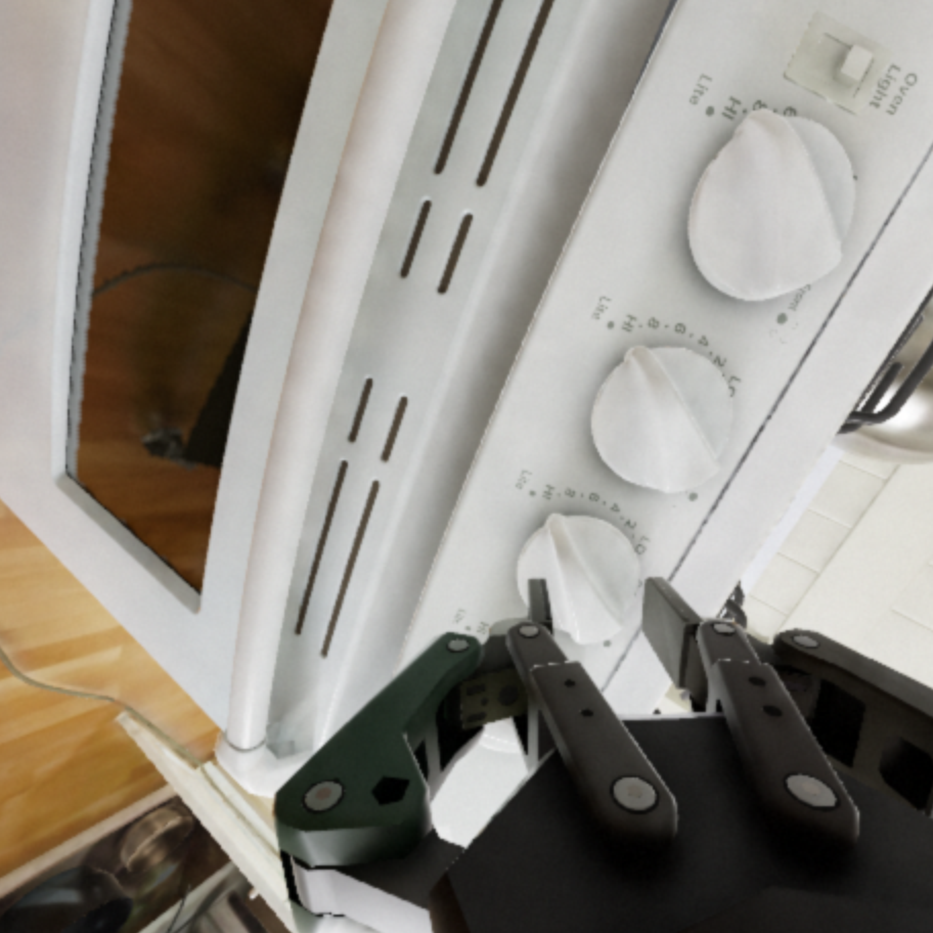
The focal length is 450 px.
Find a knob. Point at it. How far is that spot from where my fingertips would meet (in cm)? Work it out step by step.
Where the fingertips would meet: pixel (596, 604), depth ~ 16.8 cm
Knob: pixel (764, 244), depth ~ 14.3 cm
Ahead = object depth - fingertip depth = 14.3 - 16.8 = -2.5 cm
Right of the fingertips ~ 4.9 cm
Down from the fingertips ~ -11.7 cm
Straight-line distance = sqrt(ahead**2 + right**2 + down**2) = sqrt((-2.5)**2 + 4.9**2 + (-11.7)**2) = 12.9 cm
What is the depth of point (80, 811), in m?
1.137
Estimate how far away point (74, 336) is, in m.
0.343
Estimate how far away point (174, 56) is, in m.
0.265
